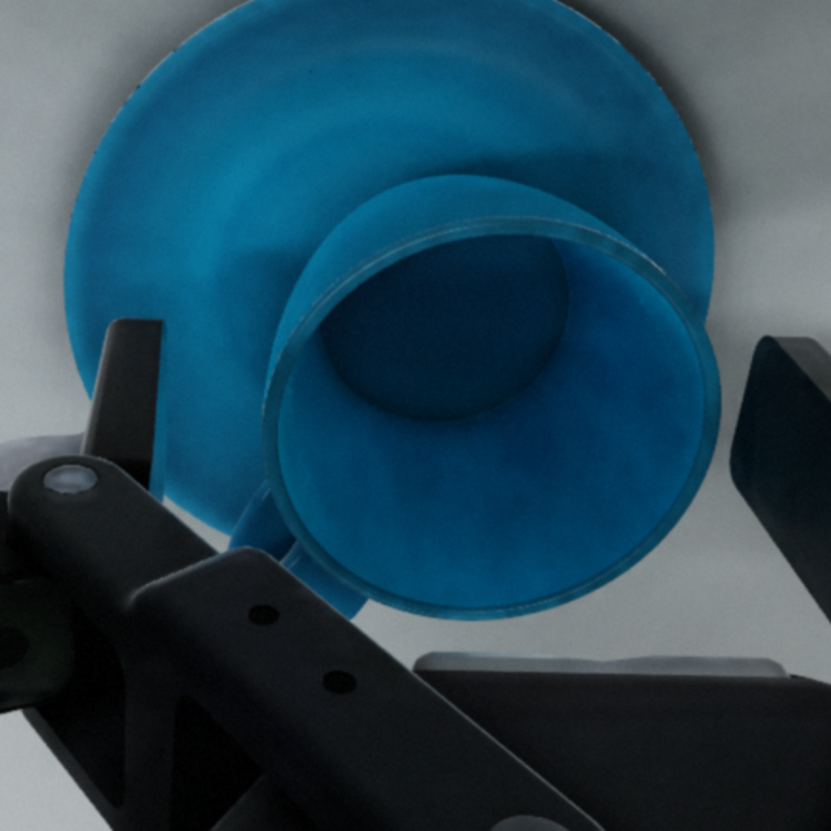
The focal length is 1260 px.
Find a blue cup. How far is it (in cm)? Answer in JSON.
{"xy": [512, 343], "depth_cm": 19.8}
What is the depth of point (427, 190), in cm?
16.6
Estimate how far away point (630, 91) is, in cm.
17.9
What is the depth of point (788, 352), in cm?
15.3
